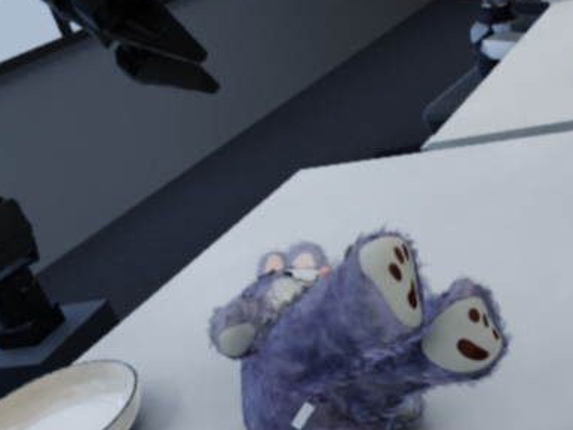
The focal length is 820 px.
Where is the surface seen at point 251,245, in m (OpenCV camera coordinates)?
(-0.044, 0.039, 1.035)

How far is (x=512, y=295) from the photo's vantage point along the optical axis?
69.9 cm

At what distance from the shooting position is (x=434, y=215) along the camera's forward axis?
3.020 ft

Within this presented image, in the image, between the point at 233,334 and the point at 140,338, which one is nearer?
the point at 233,334

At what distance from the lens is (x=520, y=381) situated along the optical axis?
23.00 inches

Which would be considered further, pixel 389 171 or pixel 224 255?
pixel 389 171

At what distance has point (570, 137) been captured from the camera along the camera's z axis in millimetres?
998

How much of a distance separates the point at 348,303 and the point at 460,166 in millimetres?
612

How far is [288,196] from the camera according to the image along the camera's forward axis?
116.5 centimetres

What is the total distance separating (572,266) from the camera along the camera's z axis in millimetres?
710

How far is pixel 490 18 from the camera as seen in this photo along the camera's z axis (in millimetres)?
1974

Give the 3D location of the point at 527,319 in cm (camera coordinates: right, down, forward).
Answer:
(19.7, 8.6, 65.6)

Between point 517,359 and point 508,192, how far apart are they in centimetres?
33.6

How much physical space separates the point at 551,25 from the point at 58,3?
1.09 m

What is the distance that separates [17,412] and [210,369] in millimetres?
190

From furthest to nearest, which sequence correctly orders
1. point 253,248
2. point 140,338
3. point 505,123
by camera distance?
point 505,123, point 253,248, point 140,338

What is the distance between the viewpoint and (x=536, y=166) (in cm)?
94.9
